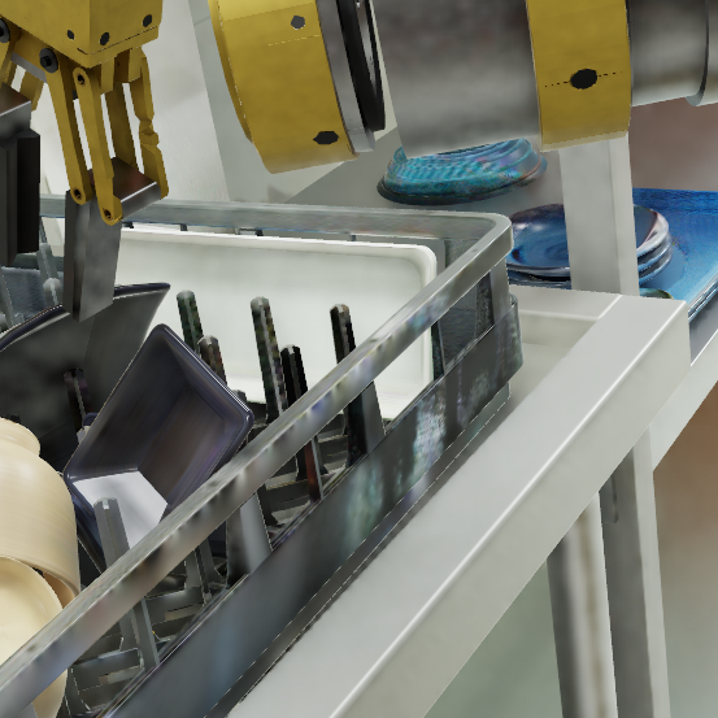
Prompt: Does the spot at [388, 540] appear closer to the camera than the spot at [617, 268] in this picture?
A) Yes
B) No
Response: A) Yes

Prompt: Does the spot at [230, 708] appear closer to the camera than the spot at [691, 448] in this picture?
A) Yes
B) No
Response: A) Yes

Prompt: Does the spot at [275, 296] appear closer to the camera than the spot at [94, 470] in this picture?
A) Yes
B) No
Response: B) No

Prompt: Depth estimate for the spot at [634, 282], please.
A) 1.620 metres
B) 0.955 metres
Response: B) 0.955 metres

